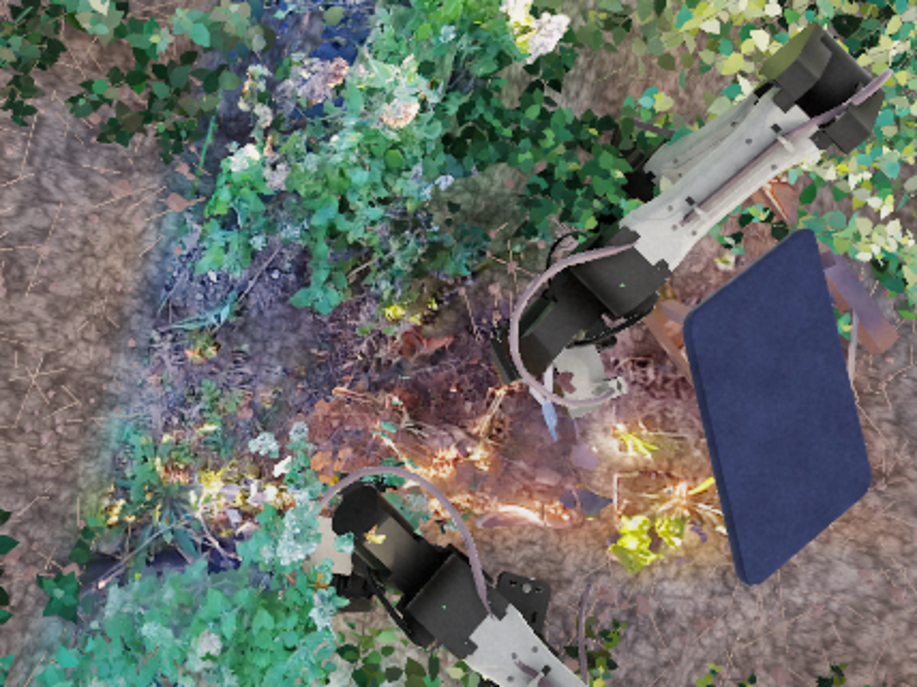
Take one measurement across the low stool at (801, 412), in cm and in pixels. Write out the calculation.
True span ≈ 28.3 cm
Opposite edges: (747, 265), (839, 516)
Apparent span = √((839 - 747)² + (516 - 265)²) = 267 px
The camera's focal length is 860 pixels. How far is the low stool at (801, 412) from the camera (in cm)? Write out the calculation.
Depth = focal length × true span / apparent span = 860 × 28.3 / 267 = 91.2 cm
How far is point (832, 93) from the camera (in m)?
0.775
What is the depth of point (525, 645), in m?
0.732
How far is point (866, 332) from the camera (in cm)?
117.4
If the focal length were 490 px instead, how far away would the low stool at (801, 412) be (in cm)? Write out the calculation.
Depth = focal length × true span / apparent span = 490 × 28.3 / 267 = 51.9 cm
